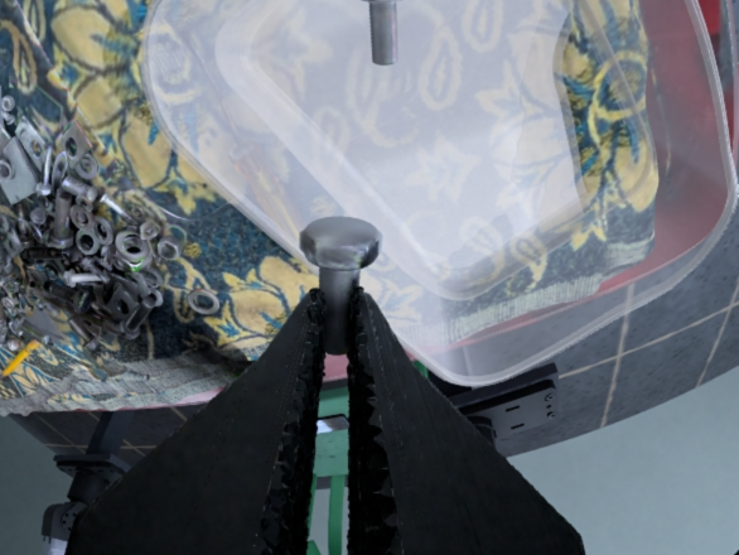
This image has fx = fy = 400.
Centering the tool tip on the washer at (136, 256) calls for a sideways translation of 13.9 centimeters to the left.
